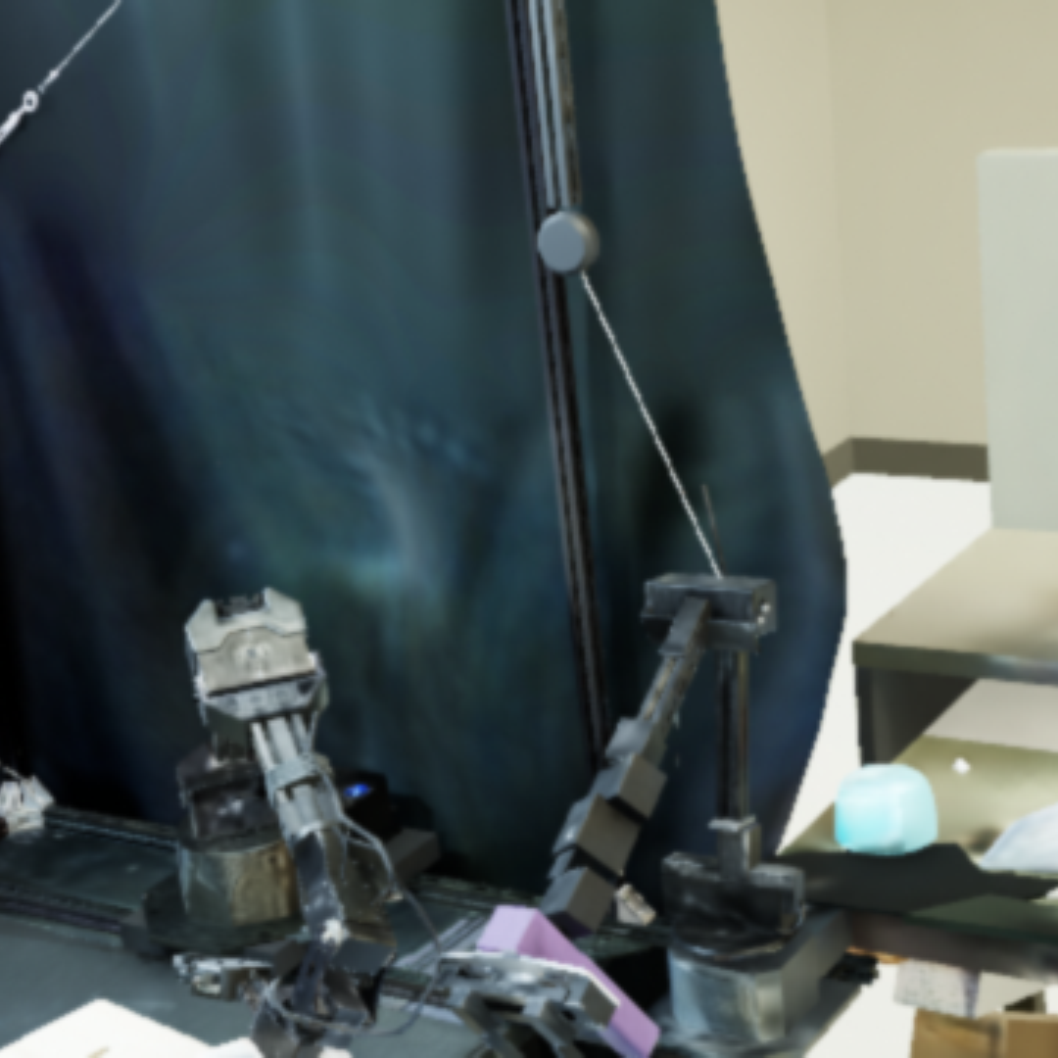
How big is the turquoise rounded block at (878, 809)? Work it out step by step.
Real size: about 9.0 cm
Endpoints: (835, 809), (934, 809)
Size in pixels = 934 - 835 = 99 px
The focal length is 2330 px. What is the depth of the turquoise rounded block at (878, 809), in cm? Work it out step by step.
Distance = focal length * real size / size in pixels = 2330 * 9.0 / 99 = 211.8 cm
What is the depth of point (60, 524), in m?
2.396
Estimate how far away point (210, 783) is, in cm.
213.2
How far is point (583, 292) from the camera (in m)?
2.025
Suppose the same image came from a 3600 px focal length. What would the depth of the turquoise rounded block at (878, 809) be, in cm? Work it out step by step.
Distance = focal length * real size / size in pixels = 3600 * 9.0 / 99 = 327.3 cm
